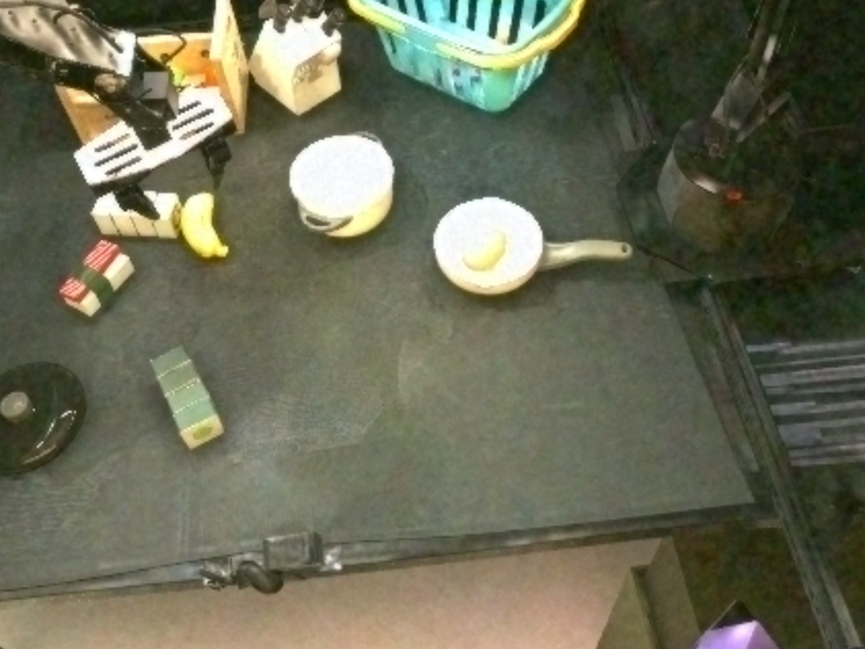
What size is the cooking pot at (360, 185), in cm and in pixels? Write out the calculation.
True size ≈ 11.5 cm
Edge pixels: (296, 201), (394, 170)
Size in the image = sqrt((394 - 296)^2 + (201 - 170)^2) = 103 px
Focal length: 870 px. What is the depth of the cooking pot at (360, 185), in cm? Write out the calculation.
Distance = focal length * true size / size in the image = 870 * 11.5 / 103 = 97.1 cm
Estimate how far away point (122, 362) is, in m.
0.89
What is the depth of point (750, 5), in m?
1.17
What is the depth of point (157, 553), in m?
0.76
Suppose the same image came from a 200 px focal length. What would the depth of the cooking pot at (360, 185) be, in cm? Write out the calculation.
Distance = focal length * true size / size in the image = 200 * 11.5 / 103 = 22.3 cm
